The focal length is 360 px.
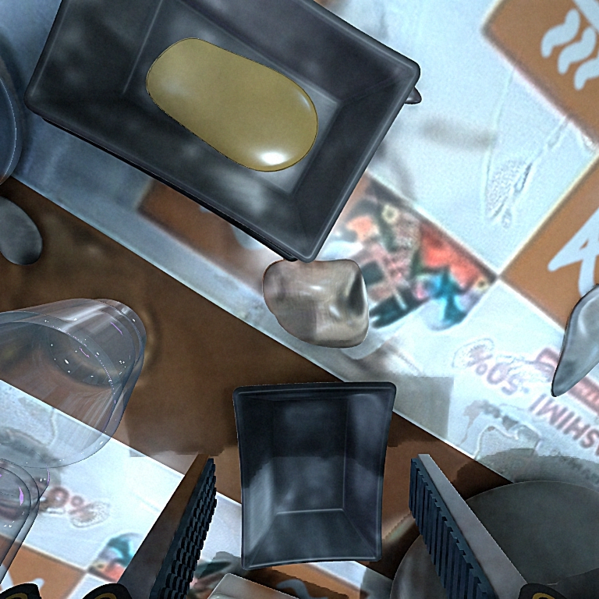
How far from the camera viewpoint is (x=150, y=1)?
109 mm

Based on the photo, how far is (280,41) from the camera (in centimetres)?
11.2

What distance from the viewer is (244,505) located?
16.2cm

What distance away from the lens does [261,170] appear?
0.124 meters

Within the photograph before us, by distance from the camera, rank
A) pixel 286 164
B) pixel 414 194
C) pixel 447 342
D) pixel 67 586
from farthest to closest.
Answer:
1. pixel 67 586
2. pixel 447 342
3. pixel 414 194
4. pixel 286 164

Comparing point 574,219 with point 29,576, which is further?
point 29,576

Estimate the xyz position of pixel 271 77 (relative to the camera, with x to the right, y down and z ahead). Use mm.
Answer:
(-9, -72, 116)

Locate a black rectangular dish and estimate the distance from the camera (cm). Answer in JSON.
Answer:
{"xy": [292, 441], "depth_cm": 17.2}

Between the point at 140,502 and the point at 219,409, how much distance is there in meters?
0.067

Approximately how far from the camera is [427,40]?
0.138 m

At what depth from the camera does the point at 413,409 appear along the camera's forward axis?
182mm

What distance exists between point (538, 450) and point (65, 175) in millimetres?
266

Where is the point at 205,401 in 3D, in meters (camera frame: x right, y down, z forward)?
(-0.045, 0.049, 0.174)

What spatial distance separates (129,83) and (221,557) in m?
0.227

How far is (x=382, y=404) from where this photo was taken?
0.153m

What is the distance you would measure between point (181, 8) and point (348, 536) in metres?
0.226

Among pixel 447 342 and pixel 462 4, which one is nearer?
pixel 462 4

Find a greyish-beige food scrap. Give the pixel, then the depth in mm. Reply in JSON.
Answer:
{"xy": [327, 319], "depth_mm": 156}

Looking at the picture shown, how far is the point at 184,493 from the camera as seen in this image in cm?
12.5
